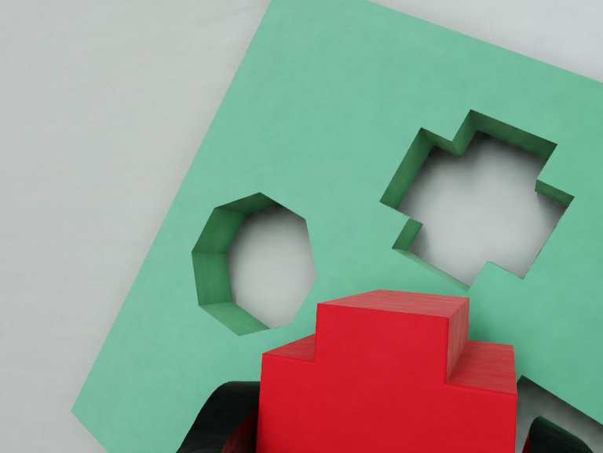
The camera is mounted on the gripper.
1. The surface at column 534, row 352 closer than the surface at column 147, row 355? (Y/N)
Y
2. How much deeper does the surface at column 49, row 432 sit in the image than the surface at column 501, row 105? Measure in cm.
9.0
3. Between the surface at column 600, row 309 and the surface at column 501, row 105, how far is it? Measure in cm.
5.4
4. how far the surface at column 6, row 376 from the surface at column 49, row 432
Measure in cm.
3.8
